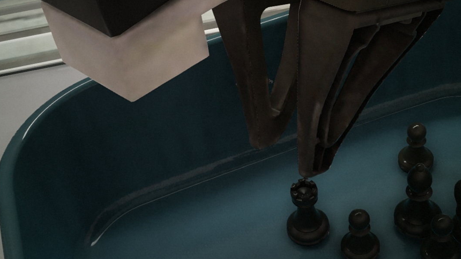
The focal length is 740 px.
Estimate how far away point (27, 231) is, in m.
0.255
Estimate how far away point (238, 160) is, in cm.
34.4
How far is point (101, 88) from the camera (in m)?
0.302
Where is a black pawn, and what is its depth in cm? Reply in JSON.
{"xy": [438, 257], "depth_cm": 28.7}
